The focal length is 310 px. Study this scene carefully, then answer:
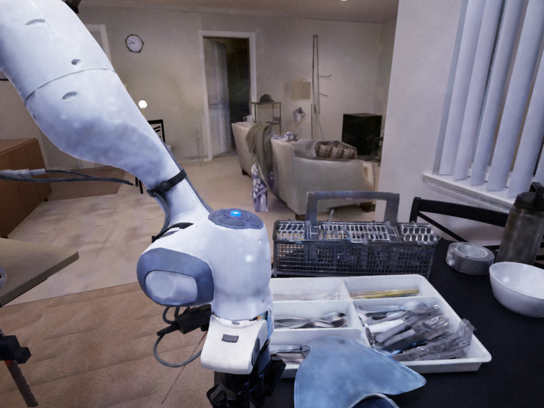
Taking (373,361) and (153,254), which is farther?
(373,361)

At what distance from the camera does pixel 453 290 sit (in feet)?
2.809

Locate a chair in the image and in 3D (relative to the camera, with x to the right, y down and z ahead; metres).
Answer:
[440,207], at (0.644, 0.013, 1.190)

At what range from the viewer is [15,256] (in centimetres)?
73.5

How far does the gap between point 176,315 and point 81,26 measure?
41.3 centimetres

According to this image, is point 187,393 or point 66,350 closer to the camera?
point 187,393

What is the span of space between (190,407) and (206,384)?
11.6 centimetres

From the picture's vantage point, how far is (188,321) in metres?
0.474

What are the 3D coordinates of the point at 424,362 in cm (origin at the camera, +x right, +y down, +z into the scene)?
(28.5, 29.5, 58.2)

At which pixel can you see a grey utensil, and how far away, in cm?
[394,331], 66.1 cm

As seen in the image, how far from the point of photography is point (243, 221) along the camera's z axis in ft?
1.277

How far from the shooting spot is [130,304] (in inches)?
76.11

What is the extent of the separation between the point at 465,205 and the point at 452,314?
0.594 metres

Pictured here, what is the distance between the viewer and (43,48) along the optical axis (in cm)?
33.0

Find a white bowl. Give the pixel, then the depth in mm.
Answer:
[517, 281], 837 mm

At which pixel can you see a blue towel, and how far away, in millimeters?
[328, 380], 525 millimeters

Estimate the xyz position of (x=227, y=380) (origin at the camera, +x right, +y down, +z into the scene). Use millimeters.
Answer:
(-65, 254, 450)

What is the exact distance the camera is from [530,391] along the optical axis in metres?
0.572

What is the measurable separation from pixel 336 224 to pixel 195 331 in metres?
1.195

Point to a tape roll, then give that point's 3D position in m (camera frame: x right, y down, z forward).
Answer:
(458, 255), at (0.559, 0.154, 0.934)

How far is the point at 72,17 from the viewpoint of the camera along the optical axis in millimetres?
359

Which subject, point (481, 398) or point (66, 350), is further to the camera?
point (66, 350)

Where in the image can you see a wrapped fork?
[439, 348]
